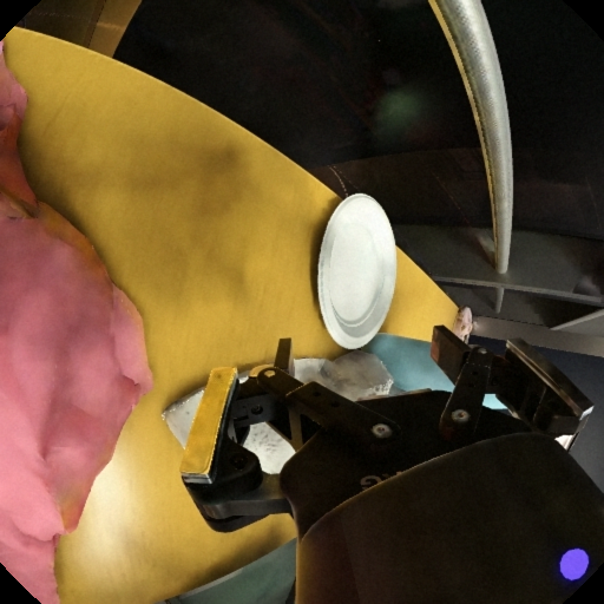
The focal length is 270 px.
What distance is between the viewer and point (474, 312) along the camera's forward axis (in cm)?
149.0

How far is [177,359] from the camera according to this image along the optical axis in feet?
0.526

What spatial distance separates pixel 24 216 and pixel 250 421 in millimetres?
128

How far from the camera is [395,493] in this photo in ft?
0.116

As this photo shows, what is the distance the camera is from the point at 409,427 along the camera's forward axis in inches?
3.01

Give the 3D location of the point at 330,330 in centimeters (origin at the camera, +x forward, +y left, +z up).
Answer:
(26.2, -2.8, -2.8)

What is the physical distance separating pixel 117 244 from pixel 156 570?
0.279 metres

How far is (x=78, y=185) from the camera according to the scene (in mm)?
100

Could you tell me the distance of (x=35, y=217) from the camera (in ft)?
0.232

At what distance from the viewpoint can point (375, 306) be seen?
1.138 feet

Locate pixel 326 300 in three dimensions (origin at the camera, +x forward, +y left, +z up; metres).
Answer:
(0.246, -0.022, 0.002)

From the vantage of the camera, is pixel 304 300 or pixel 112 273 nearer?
pixel 112 273

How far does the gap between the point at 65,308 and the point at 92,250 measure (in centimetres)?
3.7

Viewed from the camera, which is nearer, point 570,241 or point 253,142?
point 253,142

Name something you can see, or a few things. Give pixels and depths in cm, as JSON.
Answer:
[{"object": "white plate", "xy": [348, 308], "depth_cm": 30.5}]

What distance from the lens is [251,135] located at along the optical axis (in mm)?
178

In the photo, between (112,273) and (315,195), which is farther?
(315,195)

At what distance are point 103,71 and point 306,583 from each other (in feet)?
0.736
